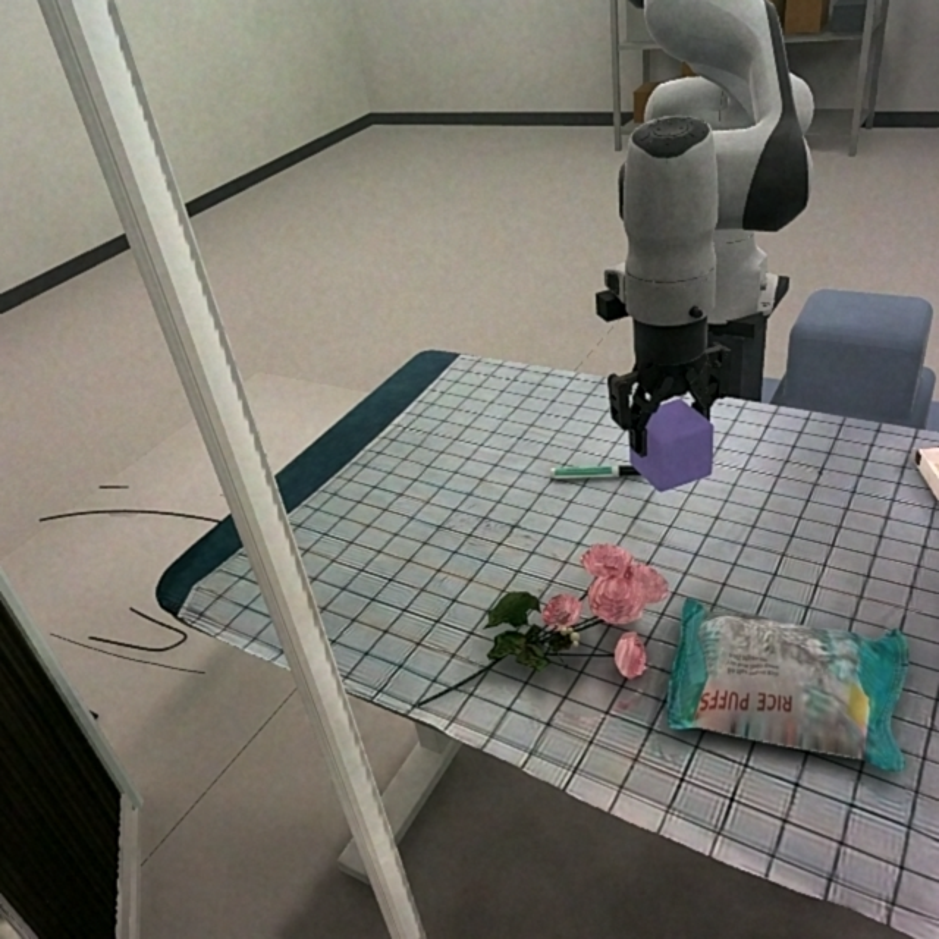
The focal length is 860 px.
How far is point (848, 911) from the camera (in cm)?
133.4
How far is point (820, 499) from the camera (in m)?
1.113
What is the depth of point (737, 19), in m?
0.880
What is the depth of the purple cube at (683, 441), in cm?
95.2
